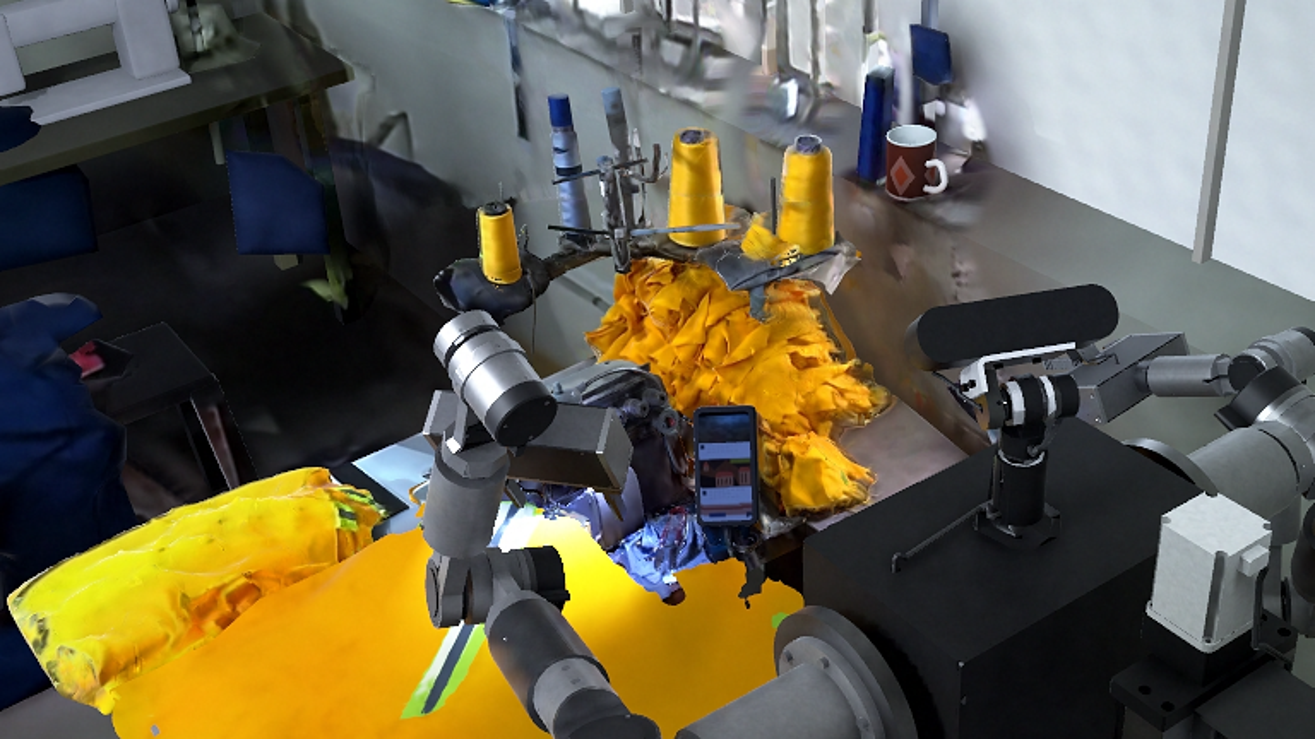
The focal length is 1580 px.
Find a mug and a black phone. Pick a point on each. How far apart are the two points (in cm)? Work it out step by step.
Mug: pixel (908, 153), depth ≈ 233.6 cm
Black phone: pixel (713, 459), depth ≈ 205.3 cm
Gap in the image plane ≈ 52.8 cm
Depth gap = 233.6 − 205.3 = 28.3 cm
Distance = √(gap in the image plane² + depth gap²) = √(52.8² + 28.3²) = 59.9 cm
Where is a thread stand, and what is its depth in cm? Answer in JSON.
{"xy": [625, 231], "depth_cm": 205.0}
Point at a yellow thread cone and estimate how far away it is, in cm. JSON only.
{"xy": [500, 238], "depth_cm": 215.2}
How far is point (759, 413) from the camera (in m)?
2.103
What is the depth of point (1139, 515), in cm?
123.6
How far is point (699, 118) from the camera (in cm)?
273.4
